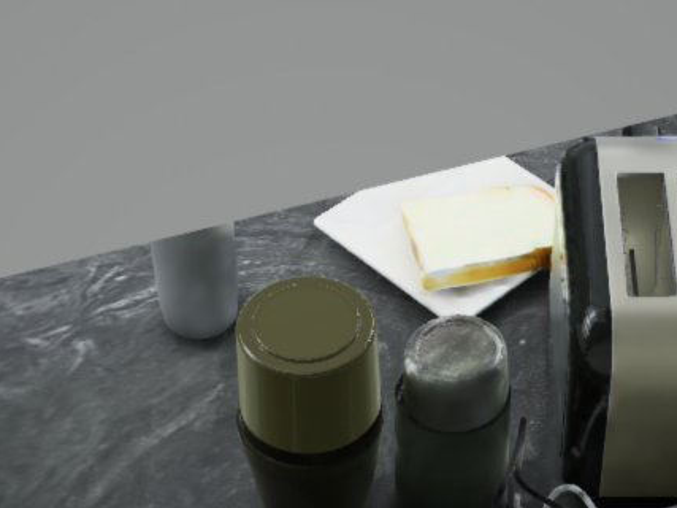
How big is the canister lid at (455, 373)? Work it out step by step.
Physical span ≈ 8.9 cm
Opposite edges: (455, 314), (455, 431)
Span in the image = 431 - 314 = 117 px
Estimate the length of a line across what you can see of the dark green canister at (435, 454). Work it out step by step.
Physical span ≈ 8.7 cm
Opposite edges: (395, 454), (508, 454)
Span in the image = 508 - 395 = 113 px
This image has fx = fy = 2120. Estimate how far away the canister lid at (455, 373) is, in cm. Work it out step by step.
Distance = focal length × physical span / span in the image = 2120 × 8.9 / 117 = 161.3 cm
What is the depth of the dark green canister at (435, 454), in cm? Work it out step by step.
Distance = focal length × physical span / span in the image = 2120 × 8.7 / 113 = 163.2 cm
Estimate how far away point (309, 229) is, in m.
1.891
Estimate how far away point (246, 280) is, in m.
1.852
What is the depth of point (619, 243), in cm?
159.8
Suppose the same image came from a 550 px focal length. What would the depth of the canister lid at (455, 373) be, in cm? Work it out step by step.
Distance = focal length × physical span / span in the image = 550 × 8.9 / 117 = 41.8 cm
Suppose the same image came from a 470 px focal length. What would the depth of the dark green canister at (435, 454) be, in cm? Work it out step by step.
Distance = focal length × physical span / span in the image = 470 × 8.7 / 113 = 36.2 cm
